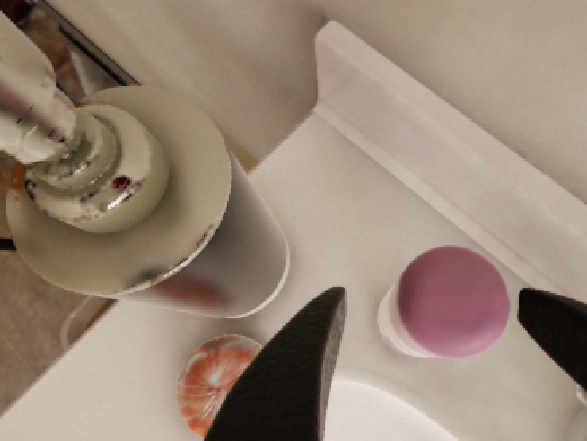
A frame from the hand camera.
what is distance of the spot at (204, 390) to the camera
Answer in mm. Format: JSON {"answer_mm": 223}
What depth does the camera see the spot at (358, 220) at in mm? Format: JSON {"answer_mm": 260}
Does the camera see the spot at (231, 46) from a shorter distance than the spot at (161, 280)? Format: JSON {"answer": false}
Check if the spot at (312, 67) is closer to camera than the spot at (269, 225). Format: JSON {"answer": false}
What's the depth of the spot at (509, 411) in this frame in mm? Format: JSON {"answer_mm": 220}
